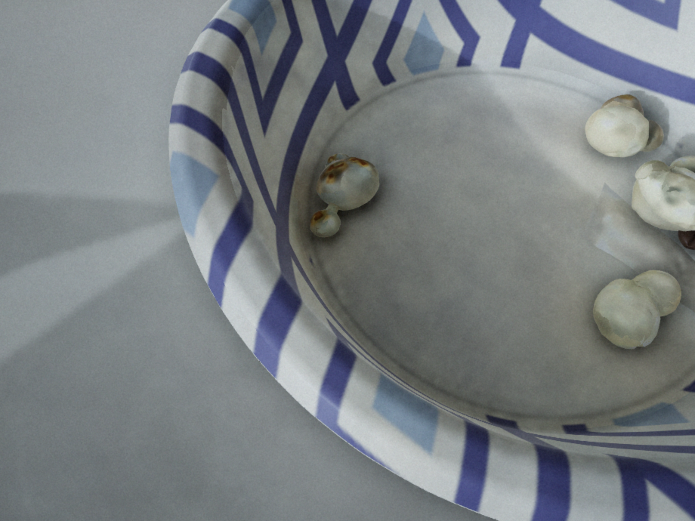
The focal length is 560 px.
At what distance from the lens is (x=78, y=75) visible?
0.16m

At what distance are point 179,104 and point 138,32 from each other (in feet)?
0.28

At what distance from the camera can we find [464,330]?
12.2cm

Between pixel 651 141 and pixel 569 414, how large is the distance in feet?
0.25

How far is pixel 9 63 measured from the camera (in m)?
0.16

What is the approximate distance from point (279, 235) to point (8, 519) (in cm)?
7.2

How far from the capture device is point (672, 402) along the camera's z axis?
0.11m

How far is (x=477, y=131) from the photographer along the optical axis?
0.15 m

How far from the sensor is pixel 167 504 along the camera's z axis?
0.342 ft

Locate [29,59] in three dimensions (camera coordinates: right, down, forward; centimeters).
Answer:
(-9.4, -5.9, 16.1)

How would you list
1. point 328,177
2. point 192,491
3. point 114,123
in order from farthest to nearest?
point 114,123 → point 328,177 → point 192,491

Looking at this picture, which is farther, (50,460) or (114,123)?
(114,123)

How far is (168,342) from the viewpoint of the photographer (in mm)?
120

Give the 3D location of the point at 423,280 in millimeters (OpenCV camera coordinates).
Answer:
(17, 5, 128)

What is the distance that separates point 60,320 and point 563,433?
0.351 feet

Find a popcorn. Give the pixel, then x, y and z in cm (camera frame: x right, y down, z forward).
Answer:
(631, 127), at (6.9, -3.2, 13.7)

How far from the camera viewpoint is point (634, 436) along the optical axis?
9.8cm
